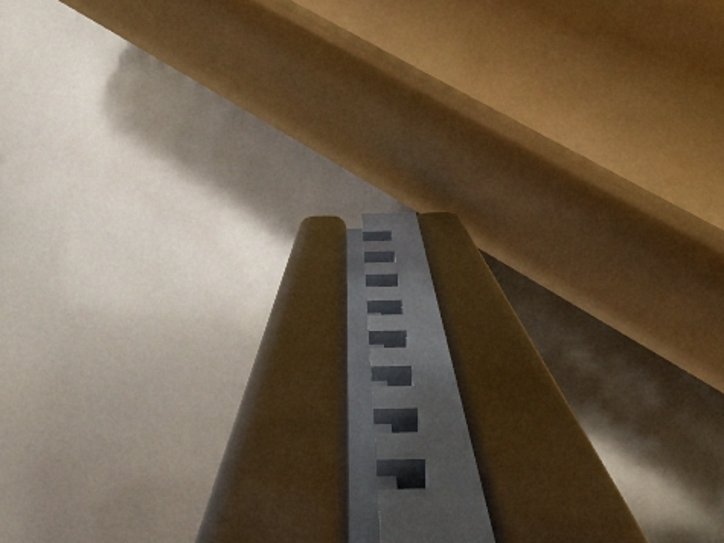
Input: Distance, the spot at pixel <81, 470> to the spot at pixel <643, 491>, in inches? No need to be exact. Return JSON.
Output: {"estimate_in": 3}
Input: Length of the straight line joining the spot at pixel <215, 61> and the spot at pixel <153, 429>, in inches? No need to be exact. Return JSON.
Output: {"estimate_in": 3}
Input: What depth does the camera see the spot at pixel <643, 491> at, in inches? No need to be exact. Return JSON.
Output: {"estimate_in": 5}
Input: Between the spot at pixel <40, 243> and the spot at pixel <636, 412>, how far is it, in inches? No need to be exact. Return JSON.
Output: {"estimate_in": 4}
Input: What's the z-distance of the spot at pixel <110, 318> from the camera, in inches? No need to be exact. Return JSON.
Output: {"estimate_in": 5}
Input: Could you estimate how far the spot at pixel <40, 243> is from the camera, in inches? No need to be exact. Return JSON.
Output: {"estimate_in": 5}
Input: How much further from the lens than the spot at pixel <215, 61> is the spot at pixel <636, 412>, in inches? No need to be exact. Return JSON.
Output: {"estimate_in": 2}
